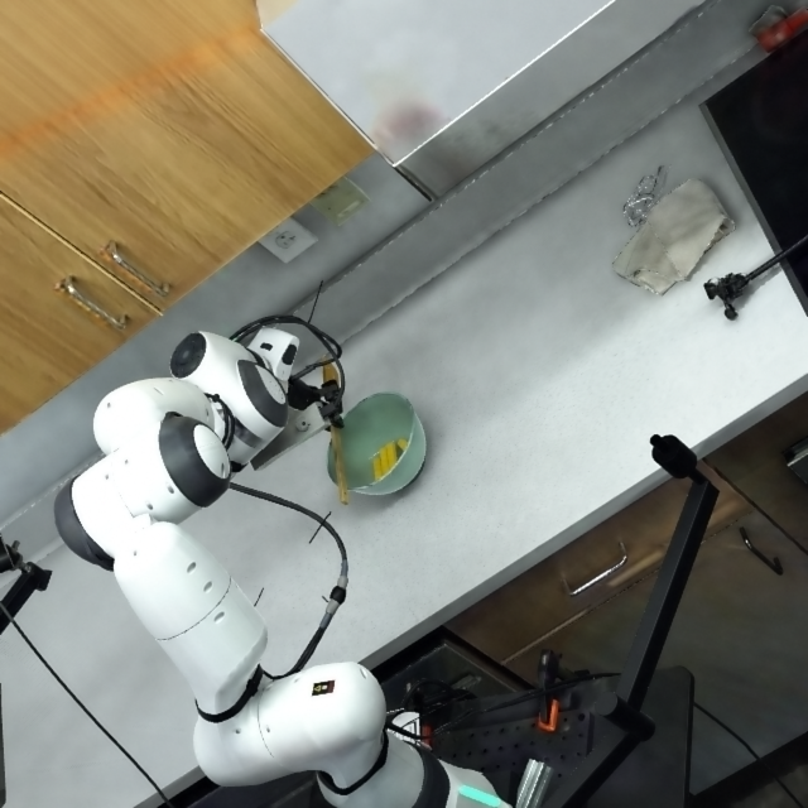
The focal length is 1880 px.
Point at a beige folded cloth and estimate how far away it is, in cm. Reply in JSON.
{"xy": [688, 208], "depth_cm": 271.5}
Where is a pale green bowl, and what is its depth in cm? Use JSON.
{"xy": [388, 409], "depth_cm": 285.6}
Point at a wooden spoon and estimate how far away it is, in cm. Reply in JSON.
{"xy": [340, 470], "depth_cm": 273.6}
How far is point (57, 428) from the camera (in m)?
3.158
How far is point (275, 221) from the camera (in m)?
2.481
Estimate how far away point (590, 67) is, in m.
2.100
